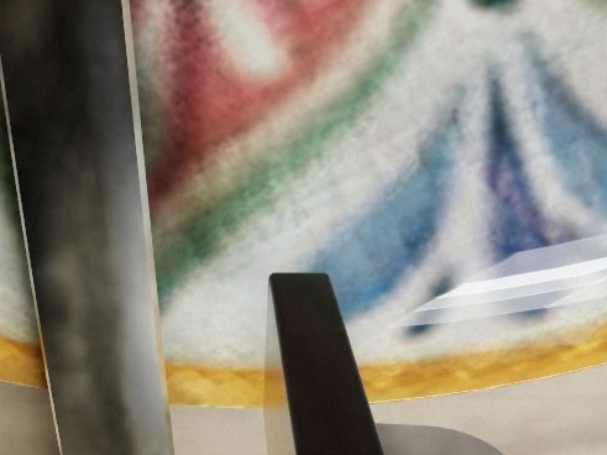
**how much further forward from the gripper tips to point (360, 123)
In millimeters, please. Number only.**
14

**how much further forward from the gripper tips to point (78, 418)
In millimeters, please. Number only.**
7

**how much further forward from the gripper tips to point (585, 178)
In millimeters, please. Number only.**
12

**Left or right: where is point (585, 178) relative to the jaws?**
right

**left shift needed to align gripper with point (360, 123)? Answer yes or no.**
No.

